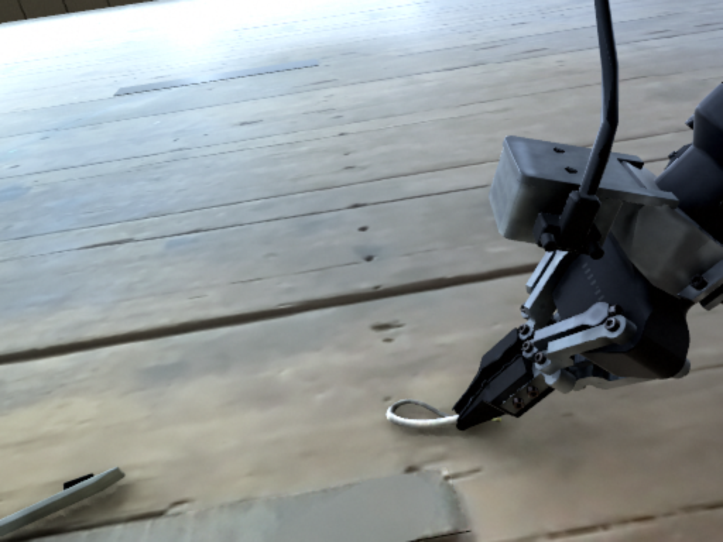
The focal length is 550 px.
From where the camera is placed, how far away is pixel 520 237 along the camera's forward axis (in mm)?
212

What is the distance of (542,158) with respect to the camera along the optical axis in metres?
0.214

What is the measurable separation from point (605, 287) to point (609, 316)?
0.023 meters

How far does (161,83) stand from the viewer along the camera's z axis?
3.604ft

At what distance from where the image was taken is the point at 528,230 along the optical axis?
0.690 ft

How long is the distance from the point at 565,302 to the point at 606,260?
0.026 metres

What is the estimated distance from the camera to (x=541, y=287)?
0.875ft

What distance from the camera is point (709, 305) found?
0.205m

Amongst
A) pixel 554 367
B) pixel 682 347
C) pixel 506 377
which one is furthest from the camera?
pixel 506 377

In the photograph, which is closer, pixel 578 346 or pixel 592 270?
pixel 578 346

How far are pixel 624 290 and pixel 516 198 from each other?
65mm

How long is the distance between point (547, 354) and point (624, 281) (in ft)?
0.146

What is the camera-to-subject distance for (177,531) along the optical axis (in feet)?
0.883

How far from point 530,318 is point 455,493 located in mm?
94

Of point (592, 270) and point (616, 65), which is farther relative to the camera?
point (592, 270)

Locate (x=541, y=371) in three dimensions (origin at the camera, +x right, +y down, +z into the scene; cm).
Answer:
(8.4, 4.7, 25.6)

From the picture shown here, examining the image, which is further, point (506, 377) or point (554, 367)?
point (506, 377)

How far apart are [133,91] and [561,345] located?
3.512ft

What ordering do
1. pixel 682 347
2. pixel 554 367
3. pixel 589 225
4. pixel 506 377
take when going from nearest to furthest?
pixel 589 225, pixel 682 347, pixel 554 367, pixel 506 377

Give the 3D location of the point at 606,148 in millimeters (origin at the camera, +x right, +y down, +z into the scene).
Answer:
(85, -42, 189)

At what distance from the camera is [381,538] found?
25.4cm

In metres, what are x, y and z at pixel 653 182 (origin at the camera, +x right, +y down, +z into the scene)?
(0.119, -0.036, 0.223)

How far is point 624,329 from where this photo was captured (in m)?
0.207
